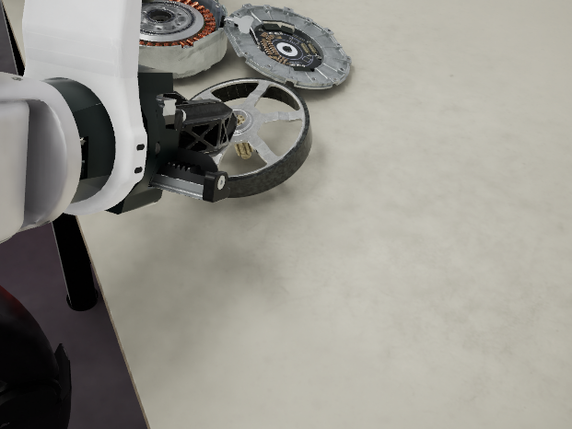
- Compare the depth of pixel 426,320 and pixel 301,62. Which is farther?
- Pixel 301,62
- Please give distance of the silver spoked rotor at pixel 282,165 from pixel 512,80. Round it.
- 22 cm
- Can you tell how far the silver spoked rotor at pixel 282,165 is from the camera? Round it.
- 40 cm
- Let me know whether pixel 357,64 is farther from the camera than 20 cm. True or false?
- True
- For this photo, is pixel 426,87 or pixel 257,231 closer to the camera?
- Pixel 257,231
